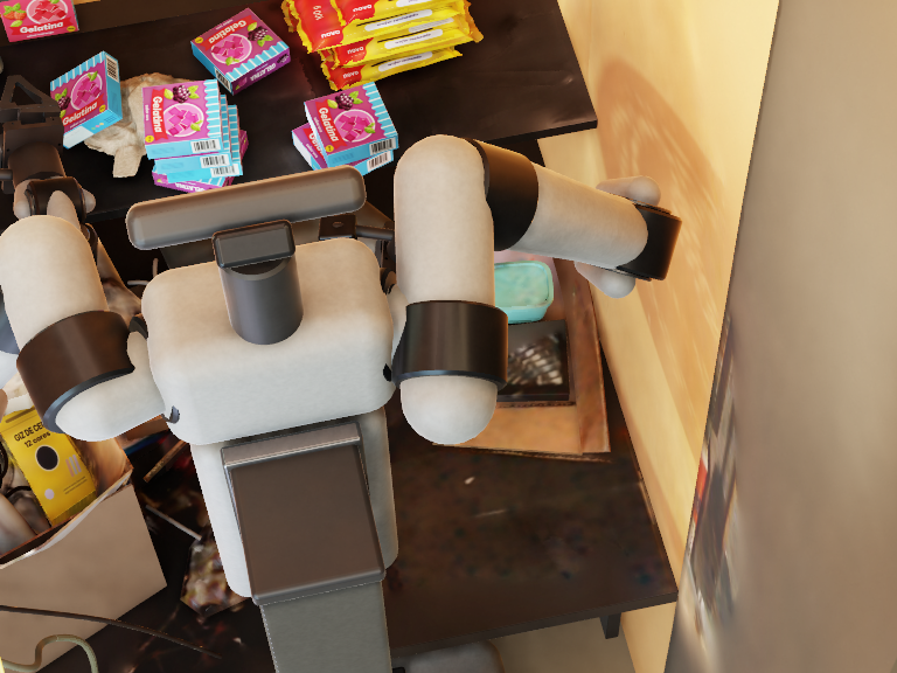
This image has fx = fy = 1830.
The purple box at (174, 134) — how wide is it in reality (meters)?
About 0.09 m across.

Give the depth of the purple box at (174, 134) relative to the camera. I need it in meters.
I'd estimate 2.10 m.

